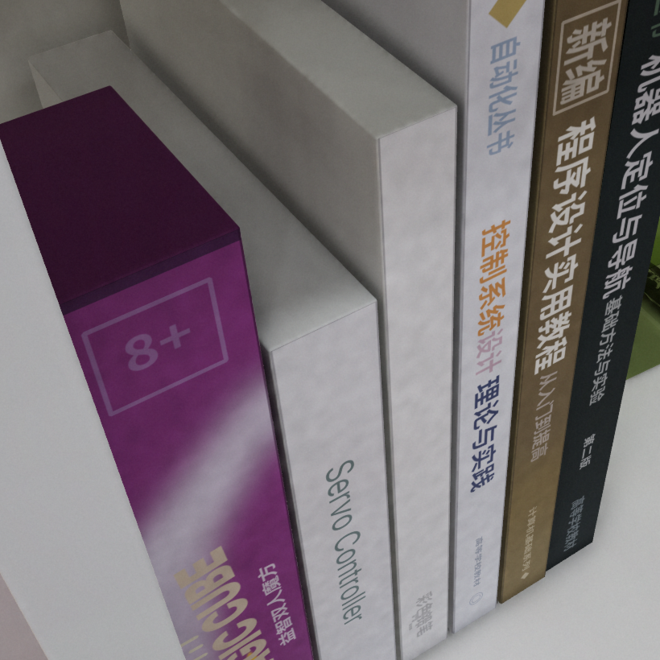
Comparing pixel (424, 12) with pixel (514, 553), the object at greater depth is pixel (514, 553).
Seen from the camera, pixel (418, 276) lies at a depth of 8.9 inches.
Pixel (61, 269) appears at a camera distance of 7.3 inches.
For pixel (47, 301) versus pixel (638, 153), the deeper object is pixel (638, 153).
Pixel (552, 600) sits 14.1 inches from the camera.
